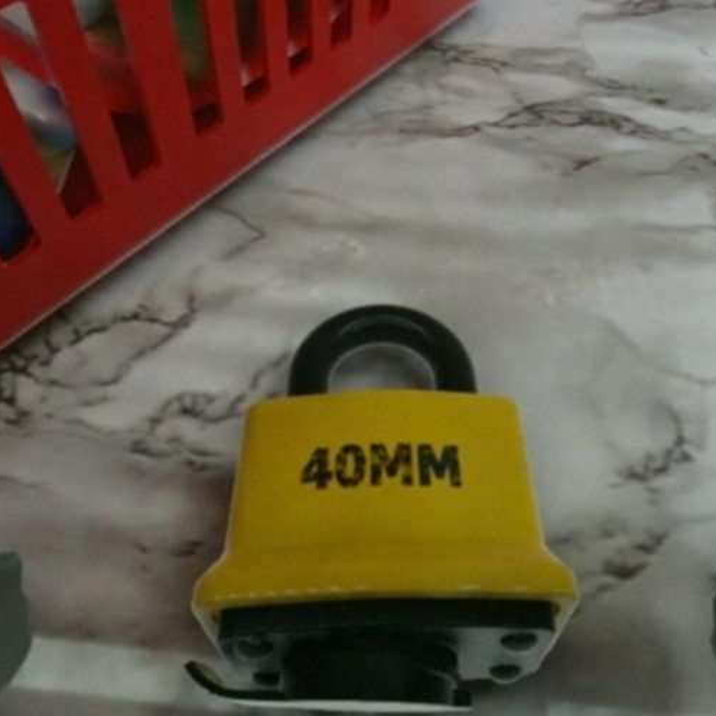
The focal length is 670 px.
**How far does the yellow padlock @ (335,520) lie from the point of view of this shot?**
About 9 cm from the camera.

**Order point (64,124) and point (419,280) by distance to the camera: which is closest?**
Closer: point (64,124)

**Depth estimate for point (449,667), please.**
The depth is 8 cm.

